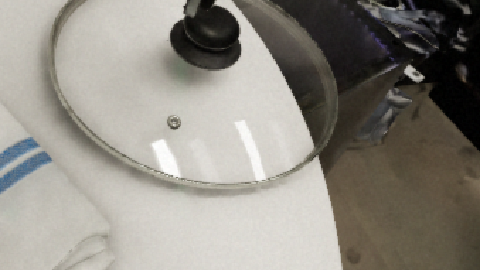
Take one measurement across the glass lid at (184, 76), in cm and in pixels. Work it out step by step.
Physical size ≈ 23.7 cm
Edges: (48, 41), (336, 116)
Size in pixels = √((336 − 48)² + (116 − 41)²) = 298 px
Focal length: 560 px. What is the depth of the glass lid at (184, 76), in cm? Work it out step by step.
Distance = focal length × physical size ÷ size in pixels = 560 × 23.7 ÷ 298 = 44.5 cm
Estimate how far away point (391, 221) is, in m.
1.302
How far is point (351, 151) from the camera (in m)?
1.418
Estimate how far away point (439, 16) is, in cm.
145.5
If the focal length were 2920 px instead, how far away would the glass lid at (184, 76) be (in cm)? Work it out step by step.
Distance = focal length × physical size ÷ size in pixels = 2920 × 23.7 ÷ 298 = 232.2 cm
